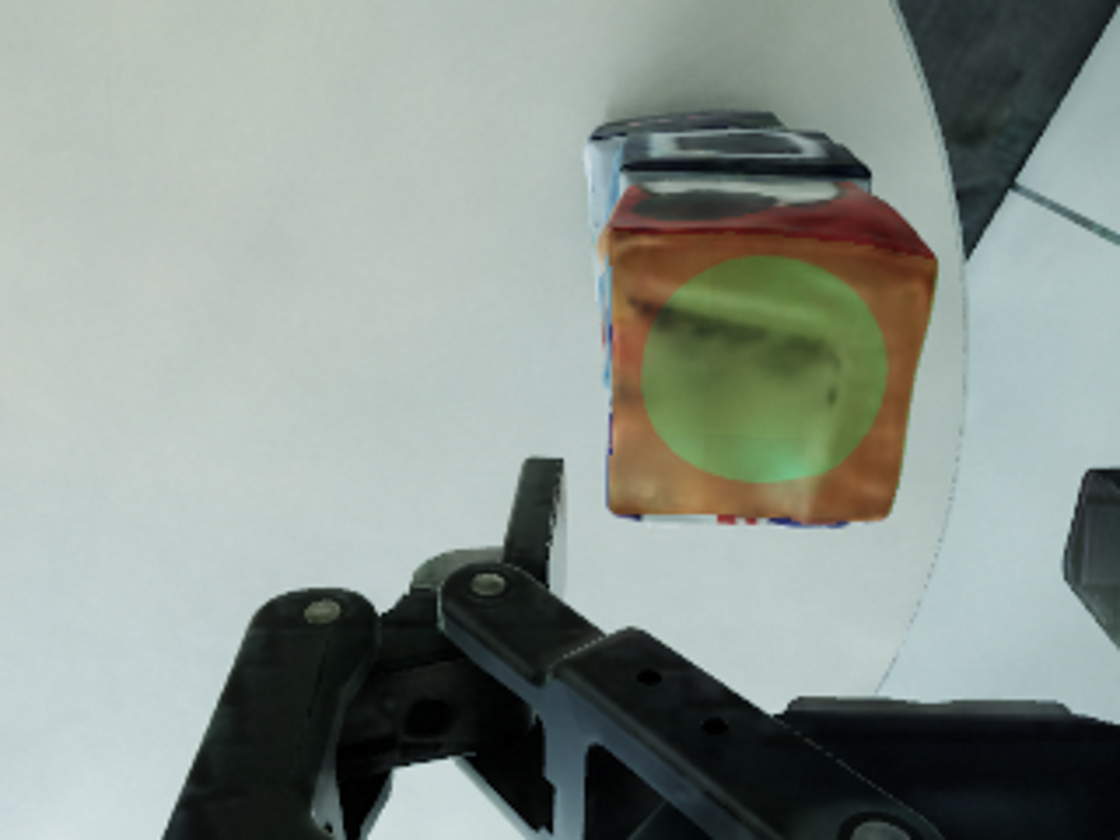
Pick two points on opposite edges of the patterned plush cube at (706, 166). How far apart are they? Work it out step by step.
Physical size ≈ 8.0 cm
Opposite edges: (609, 177), (850, 151)
Apparent size = √((850 - 609)² + (177 - 151)²) = 242 px
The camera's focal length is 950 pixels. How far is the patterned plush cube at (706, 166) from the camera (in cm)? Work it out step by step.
Distance = focal length × physical size / apparent size = 950 × 8.0 / 242 = 31.4 cm
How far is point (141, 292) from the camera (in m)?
0.483
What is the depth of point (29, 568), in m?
0.559
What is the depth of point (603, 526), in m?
0.537
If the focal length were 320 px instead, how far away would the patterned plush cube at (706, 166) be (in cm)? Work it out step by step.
Distance = focal length × physical size / apparent size = 320 × 8.0 / 242 = 10.6 cm
